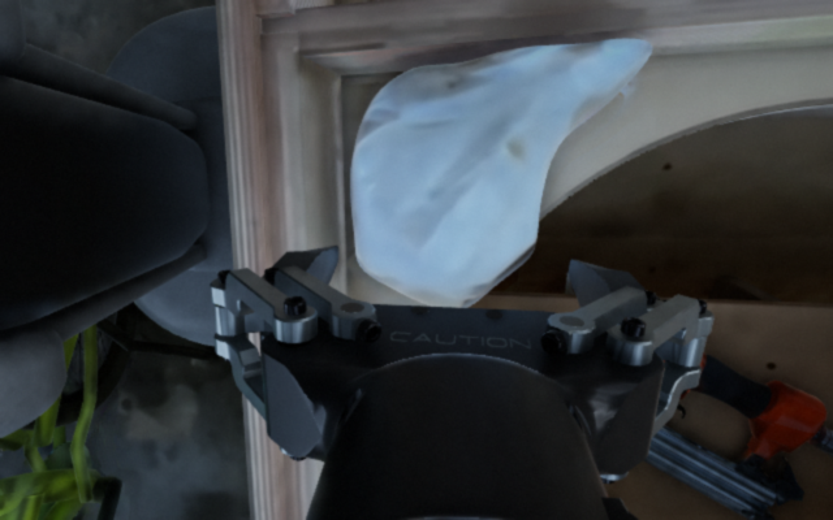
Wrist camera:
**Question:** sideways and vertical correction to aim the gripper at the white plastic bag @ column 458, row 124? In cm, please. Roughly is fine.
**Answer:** Right by 0 centimetres, up by 6 centimetres

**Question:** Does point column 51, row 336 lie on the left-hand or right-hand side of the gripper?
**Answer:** Left

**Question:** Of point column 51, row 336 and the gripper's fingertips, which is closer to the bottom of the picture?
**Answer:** Point column 51, row 336

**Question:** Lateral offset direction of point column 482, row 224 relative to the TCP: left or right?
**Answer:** Right

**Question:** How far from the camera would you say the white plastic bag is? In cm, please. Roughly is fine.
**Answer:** 23 centimetres

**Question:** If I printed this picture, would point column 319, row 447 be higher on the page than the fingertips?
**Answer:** No

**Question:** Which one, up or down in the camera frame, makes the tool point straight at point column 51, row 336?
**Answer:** Down

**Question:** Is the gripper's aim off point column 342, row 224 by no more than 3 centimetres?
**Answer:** No

